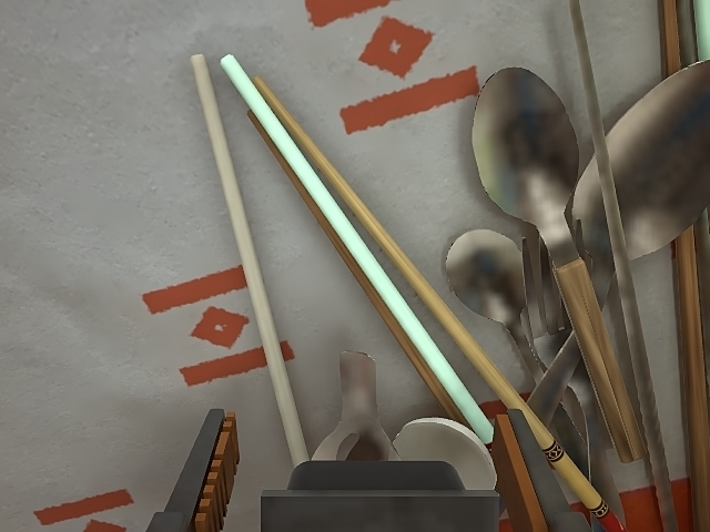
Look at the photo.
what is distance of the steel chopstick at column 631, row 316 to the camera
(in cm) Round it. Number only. 20
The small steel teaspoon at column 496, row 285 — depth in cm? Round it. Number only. 21
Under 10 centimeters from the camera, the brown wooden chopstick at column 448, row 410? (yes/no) No.
